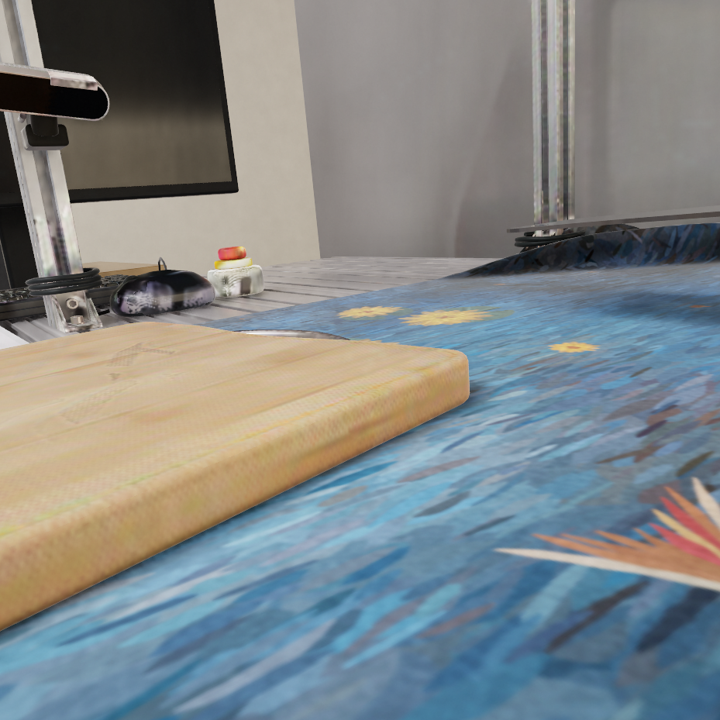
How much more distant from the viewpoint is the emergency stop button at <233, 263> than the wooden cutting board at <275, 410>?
0.444 m
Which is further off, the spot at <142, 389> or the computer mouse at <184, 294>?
the computer mouse at <184, 294>
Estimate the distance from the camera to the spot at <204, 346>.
0.283 m
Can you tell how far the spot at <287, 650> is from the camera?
0.104 m
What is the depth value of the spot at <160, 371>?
0.240 m
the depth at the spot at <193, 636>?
0.110 m
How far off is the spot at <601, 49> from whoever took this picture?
0.659 m
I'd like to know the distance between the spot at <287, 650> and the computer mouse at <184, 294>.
0.487 m
